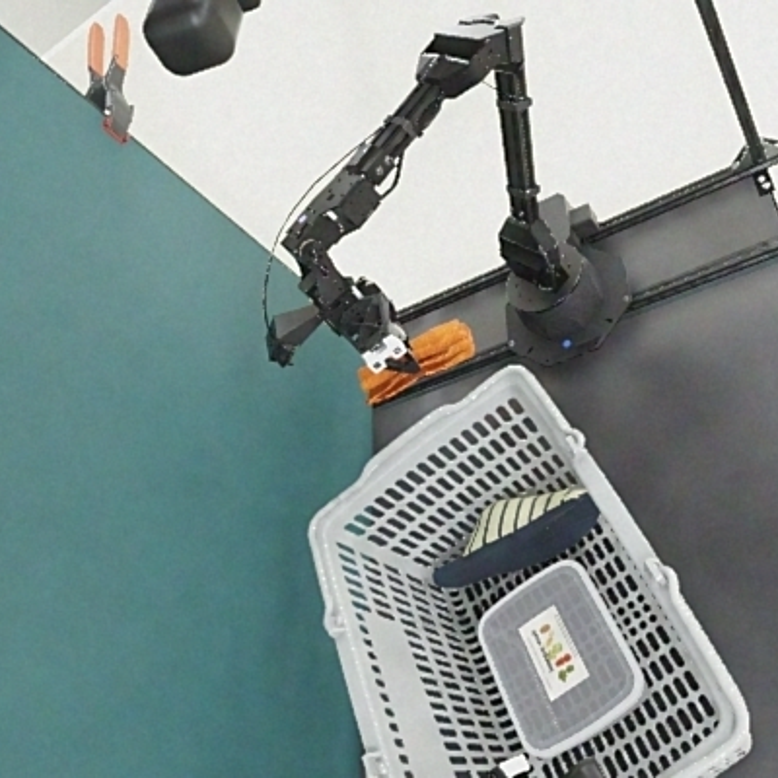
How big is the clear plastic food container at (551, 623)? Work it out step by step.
Actual size: about 18.7 cm
Edges: (517, 588), (597, 734)
Size in pixels = sqrt((597 - 517)^2 + (734 - 588)^2) = 166 px
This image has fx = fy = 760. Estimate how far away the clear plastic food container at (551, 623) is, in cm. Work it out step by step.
Distance = focal length * actual size / size in pixels = 760 * 18.7 / 166 = 85.6 cm
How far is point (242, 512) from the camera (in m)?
1.008
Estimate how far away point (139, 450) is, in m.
0.896
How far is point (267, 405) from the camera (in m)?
1.117
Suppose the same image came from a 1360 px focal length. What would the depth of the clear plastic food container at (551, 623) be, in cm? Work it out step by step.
Distance = focal length * actual size / size in pixels = 1360 * 18.7 / 166 = 153.2 cm
